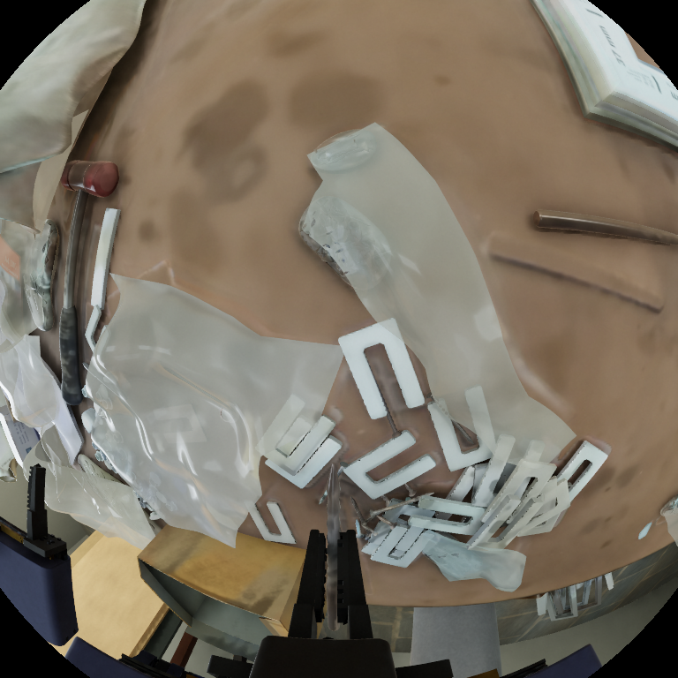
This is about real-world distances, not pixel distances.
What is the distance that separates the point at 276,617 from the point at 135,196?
330 millimetres

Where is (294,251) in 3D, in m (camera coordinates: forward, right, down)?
(0.151, -0.024, -0.048)

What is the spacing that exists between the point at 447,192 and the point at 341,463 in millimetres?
168

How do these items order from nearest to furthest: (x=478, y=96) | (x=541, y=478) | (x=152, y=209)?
(x=478, y=96) → (x=541, y=478) → (x=152, y=209)

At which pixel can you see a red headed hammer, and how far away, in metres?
[101, 185], 0.150 metres

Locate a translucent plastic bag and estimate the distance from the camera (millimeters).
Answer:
[168,383], 177 millimeters

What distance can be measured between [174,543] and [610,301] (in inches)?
15.14

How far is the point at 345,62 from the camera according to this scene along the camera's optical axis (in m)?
0.118

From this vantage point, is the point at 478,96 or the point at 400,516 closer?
the point at 478,96

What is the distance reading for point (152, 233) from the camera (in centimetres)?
16.9

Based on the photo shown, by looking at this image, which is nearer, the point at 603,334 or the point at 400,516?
the point at 603,334

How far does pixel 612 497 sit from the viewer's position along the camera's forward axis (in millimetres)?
137

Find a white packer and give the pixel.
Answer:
(402, 372)

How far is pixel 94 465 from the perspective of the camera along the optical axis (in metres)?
0.257

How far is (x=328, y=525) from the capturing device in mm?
95

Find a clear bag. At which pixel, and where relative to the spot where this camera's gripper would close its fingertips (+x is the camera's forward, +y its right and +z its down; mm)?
(26, 374), offset (94, -367, -44)

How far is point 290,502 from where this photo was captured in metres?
0.194

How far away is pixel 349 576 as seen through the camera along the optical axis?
0.079 m

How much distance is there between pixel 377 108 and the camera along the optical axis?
0.404ft

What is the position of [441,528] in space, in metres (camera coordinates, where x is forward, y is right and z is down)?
(0.160, 0.070, 0.129)

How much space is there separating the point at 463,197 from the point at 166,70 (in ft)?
0.854
